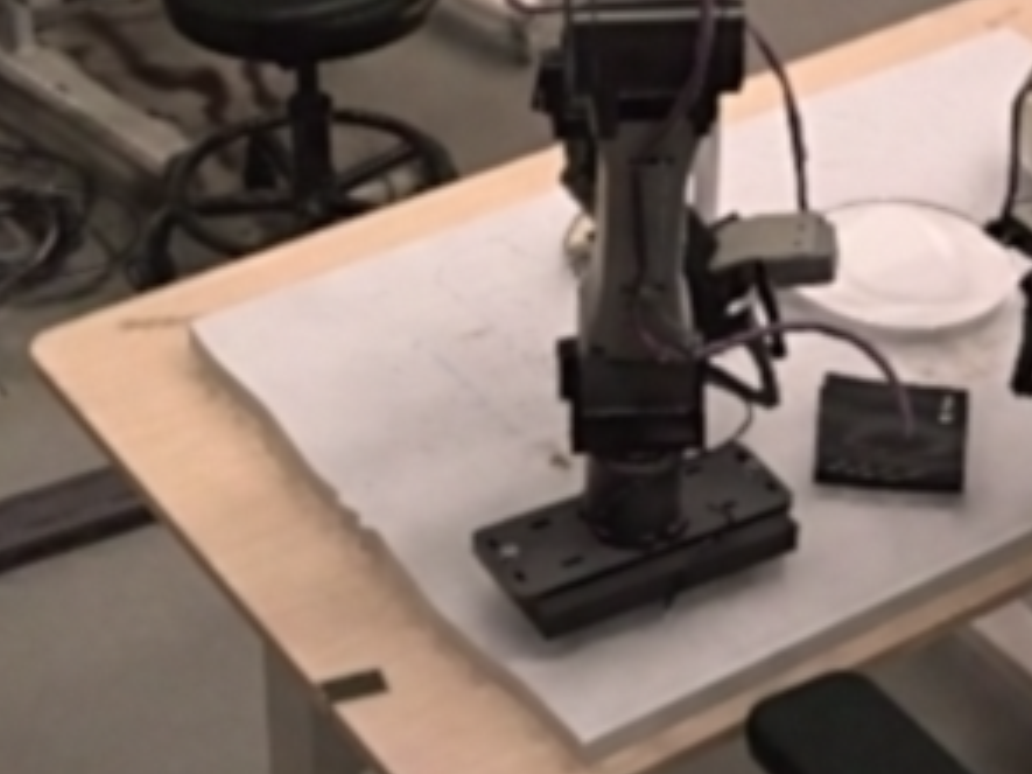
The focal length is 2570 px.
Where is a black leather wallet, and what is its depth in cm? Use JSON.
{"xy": [862, 418], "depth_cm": 171.6}
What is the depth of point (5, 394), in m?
2.850
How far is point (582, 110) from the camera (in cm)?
160.4
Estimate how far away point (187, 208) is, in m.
2.917
